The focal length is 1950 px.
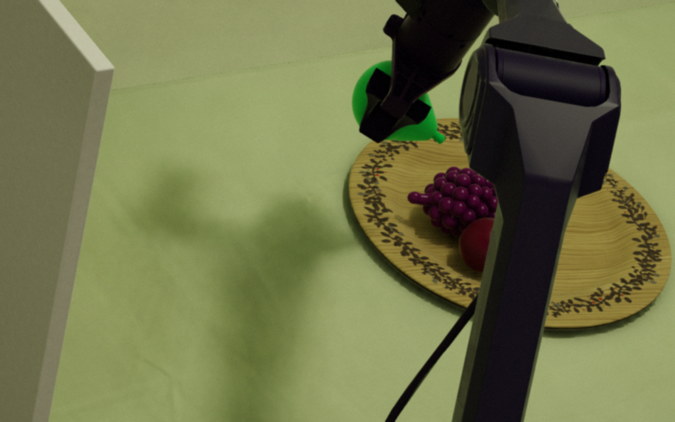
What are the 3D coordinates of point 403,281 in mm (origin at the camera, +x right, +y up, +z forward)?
(59, -63, 1740)

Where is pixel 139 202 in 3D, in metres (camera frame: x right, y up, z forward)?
(-0.177, 0.007, 1.746)

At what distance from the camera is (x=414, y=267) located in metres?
1.738

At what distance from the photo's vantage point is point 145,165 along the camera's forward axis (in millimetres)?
1792

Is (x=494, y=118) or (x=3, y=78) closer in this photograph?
(x=3, y=78)

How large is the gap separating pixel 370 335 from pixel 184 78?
389 millimetres

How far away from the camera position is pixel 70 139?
0.805 meters

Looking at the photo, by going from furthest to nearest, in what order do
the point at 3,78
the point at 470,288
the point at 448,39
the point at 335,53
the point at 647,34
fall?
the point at 647,34 → the point at 335,53 → the point at 470,288 → the point at 448,39 → the point at 3,78

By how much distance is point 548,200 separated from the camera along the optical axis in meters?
1.233

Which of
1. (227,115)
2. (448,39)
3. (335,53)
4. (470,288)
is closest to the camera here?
(448,39)

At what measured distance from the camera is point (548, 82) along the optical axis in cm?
126.9

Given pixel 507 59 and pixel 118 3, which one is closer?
pixel 507 59

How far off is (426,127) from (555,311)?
208mm

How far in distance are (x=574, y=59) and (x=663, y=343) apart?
1.672 feet

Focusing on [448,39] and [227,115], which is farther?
[227,115]

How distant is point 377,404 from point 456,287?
17.2 cm

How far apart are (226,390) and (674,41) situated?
855 millimetres

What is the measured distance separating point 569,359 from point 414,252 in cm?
16.9

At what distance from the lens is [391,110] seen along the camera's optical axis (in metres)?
1.574

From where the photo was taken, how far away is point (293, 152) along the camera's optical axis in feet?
6.109

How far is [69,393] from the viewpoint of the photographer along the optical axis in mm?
1531

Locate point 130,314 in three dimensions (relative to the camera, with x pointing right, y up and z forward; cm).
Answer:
(-17.2, -8.6, 162.2)

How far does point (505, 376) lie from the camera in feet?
4.117
